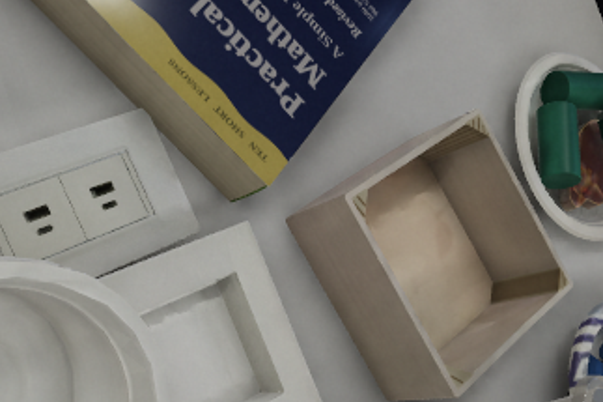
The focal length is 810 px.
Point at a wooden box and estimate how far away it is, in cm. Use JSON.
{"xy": [443, 210], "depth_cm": 56.2}
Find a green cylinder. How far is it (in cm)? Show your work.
Location: (566, 167)
Opposite edges: (556, 101), (560, 188)
Size in pixels = √((560 - 556)² + (188 - 101)²) = 87 px
Actual size ≈ 6.6 cm
Distance = focal length × actual size / size in pixels = 810 × 6.6 / 87 = 61.4 cm
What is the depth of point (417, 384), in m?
0.477
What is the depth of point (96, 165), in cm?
43.4
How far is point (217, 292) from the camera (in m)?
0.451
